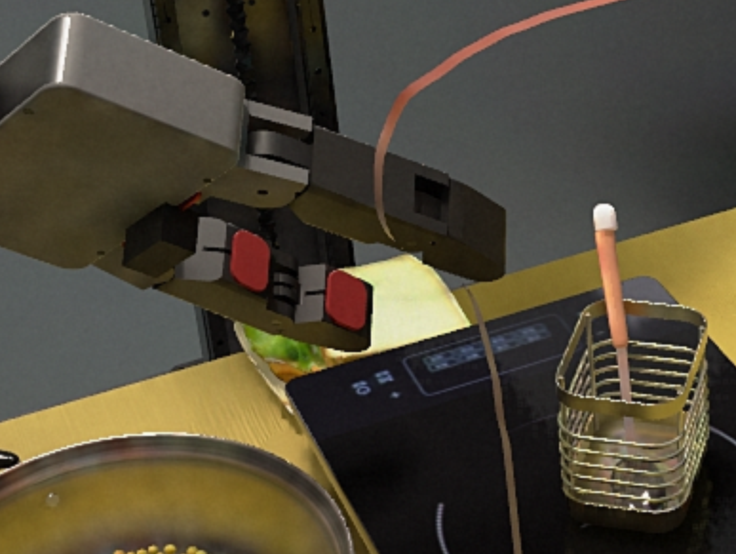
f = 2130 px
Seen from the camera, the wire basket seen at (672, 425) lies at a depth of 133cm.
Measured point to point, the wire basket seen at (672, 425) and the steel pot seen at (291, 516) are 24cm apart.
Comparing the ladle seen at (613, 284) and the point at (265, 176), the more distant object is the ladle seen at (613, 284).
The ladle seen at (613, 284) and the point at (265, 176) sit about 27cm from each other.
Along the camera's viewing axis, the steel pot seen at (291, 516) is 131cm out.
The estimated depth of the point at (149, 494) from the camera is 135cm.
